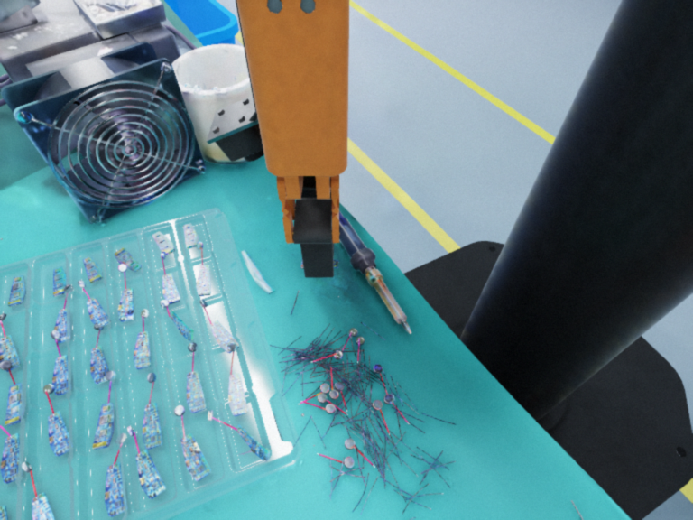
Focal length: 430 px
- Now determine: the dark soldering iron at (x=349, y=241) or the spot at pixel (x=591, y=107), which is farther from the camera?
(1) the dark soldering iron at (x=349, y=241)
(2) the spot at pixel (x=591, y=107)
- 1
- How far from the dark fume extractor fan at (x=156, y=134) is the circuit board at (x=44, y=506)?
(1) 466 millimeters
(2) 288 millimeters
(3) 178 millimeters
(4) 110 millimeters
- 2
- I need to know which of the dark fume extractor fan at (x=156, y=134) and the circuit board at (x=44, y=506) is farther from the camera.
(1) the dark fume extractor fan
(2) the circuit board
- 1
